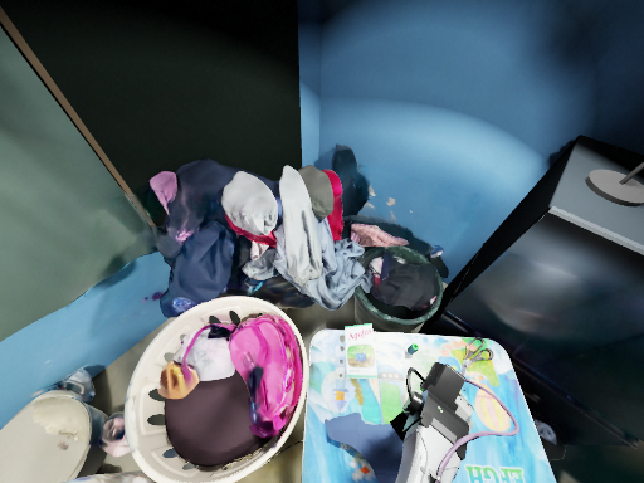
Q: Can you tell me which is farther away, point x=193, y=38 or the round cream container at x=73, y=433?
A: round cream container at x=73, y=433
Q: What depth would a depth sensor at the camera report for the cream laundry basket at x=162, y=471, in inches?
A: 22.5
Q: Which is closer to where the photo was taken from, point x=283, y=405 or the light grey garment at x=296, y=240?
A: point x=283, y=405
Q: How far does the navy garment at x=195, y=271 sit from the round cream container at x=73, y=433, in inches?
A: 30.7
Q: camera-to-point x=53, y=454 minus camera-to-point x=126, y=421, in inches?
A: 10.3
Q: closer one? point x=133, y=184 / point x=83, y=64
A: point x=83, y=64
Q: camera to point x=237, y=349 distance pls
(Unit: inches)
A: 31.7
